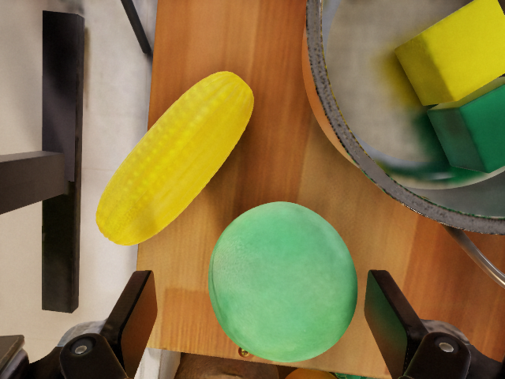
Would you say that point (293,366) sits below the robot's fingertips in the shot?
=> Yes.
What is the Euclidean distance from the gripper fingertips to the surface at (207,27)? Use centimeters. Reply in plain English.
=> Straight-line range from the fingertips to the surface at (207,27): 11.2 centimeters.
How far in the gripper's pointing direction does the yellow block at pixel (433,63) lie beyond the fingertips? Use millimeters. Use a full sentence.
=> To be level with the yellow block at pixel (433,63), the gripper must still advance 11 millimeters.
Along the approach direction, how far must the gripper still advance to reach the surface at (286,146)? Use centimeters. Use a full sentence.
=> Counting only the direction the gripper points, the surface at (286,146) is ahead of the jaw tips by 3.7 centimeters.
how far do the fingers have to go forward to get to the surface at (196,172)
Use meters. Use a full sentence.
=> The along-axis distance from the fingertips to the surface at (196,172) works out to 0.008 meters.
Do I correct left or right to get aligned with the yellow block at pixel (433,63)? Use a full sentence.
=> To reach the yellow block at pixel (433,63), the hand has to go right.
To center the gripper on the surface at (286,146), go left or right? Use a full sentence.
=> With respect to the fingers, the surface at (286,146) is located on the right.
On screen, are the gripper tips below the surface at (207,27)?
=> Yes.
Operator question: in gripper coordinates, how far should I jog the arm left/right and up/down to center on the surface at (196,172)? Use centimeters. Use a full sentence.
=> The in-plane displacement from the gripper axis to the surface at (196,172) amounts to 2.6 centimeters to the left and 4.1 centimeters up.
